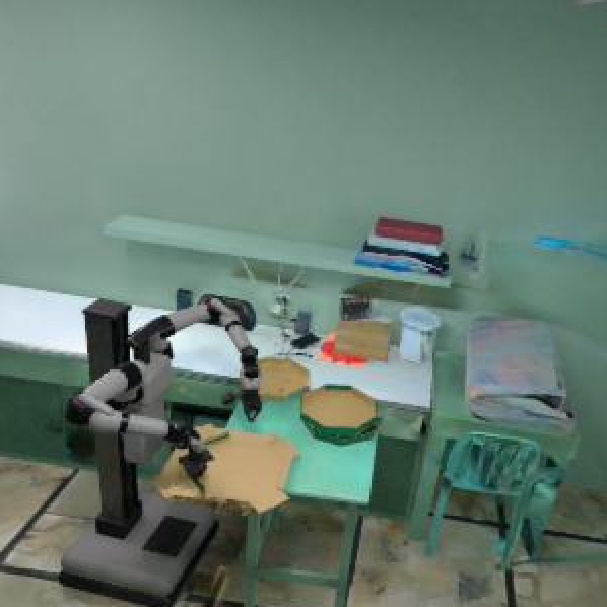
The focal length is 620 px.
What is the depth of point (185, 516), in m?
2.747
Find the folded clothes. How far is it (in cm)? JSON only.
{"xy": [423, 240], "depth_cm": 286.4}
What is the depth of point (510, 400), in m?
2.662
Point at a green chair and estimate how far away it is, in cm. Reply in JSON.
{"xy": [500, 461], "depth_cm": 271.6}
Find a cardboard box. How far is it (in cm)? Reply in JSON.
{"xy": [374, 335], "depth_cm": 305.5}
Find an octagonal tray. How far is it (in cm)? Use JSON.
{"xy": [350, 413], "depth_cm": 263.4}
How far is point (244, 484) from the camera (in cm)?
218.4
